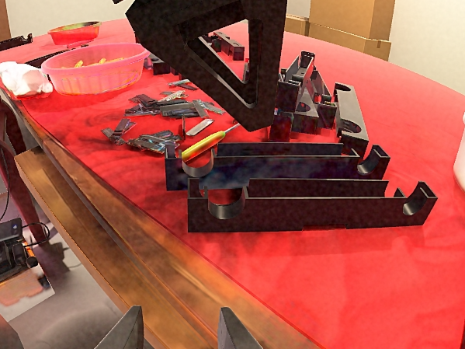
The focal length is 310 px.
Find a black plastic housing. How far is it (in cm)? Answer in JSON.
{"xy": [351, 208], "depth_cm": 18.6}
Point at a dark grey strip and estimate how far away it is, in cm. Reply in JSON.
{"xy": [141, 142], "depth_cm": 28.4}
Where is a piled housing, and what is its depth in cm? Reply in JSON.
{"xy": [292, 96], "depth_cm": 27.5}
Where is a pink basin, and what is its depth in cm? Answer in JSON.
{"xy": [81, 84], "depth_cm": 38.6}
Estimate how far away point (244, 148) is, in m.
0.237
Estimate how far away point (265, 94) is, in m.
0.143
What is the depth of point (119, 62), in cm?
37.5
